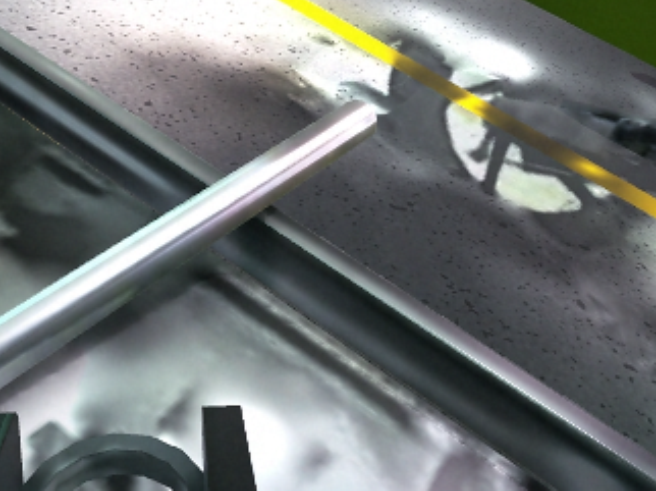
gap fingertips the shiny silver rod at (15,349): 0.071 m
